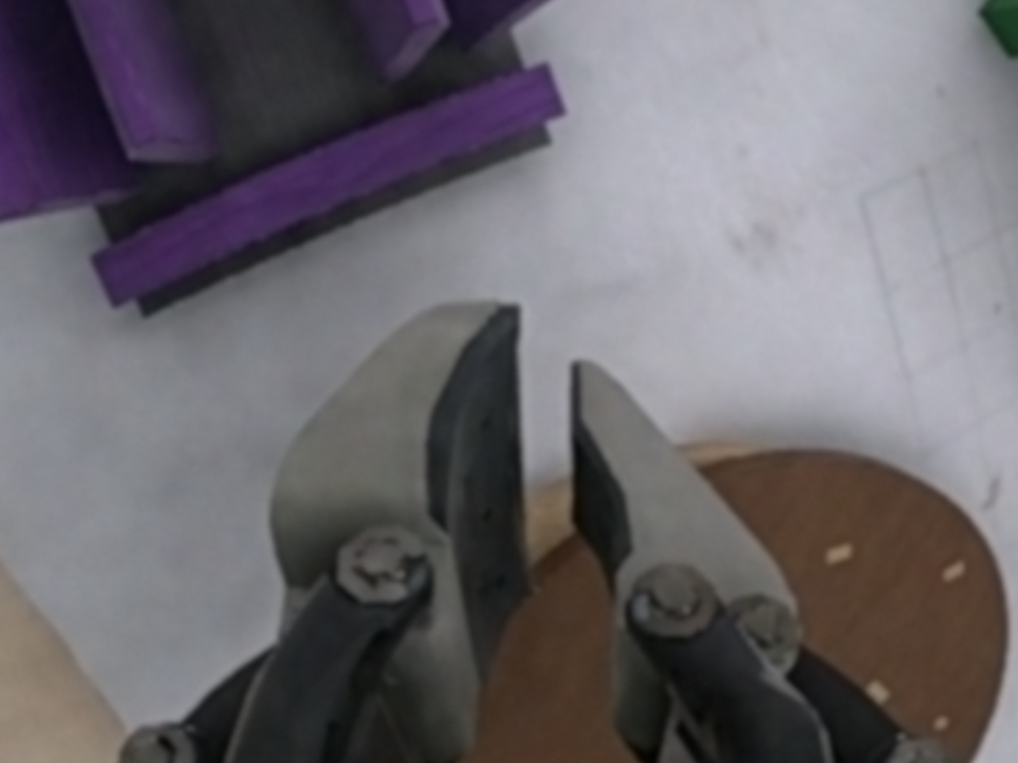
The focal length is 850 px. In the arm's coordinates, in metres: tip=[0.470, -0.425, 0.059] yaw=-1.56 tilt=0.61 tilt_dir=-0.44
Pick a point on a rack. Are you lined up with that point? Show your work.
Rack: pixel (190, 40)
Spot straight below the gripper: (500, 318)
Offset right in the picture ≈ -0.057 m
Offset up in the picture ≈ 0.058 m
Picture right, in the arm's axes = (cos(yaw), sin(yaw)) = (cos(-1.56), sin(-1.56)) = (0.011, -1.000)
Picture up, in the arm's axes = (-sin(yaw), cos(yaw)) = (1.000, 0.011)
Move = offset right * picture right + offset up * picture up = -0.057 * (0.011, -1.000) + 0.058 * (1.000, 0.011) = (0.057, 0.058) m
Goal = tip + move = (0.470, -0.425) + (0.057, 0.058) = (0.527, -0.367) m
Length of the move = sqrt(0.057^2 + 0.058^2) = 0.081 m
Lined up (within 0.02 m)? 0.081 >= 0.02, so no
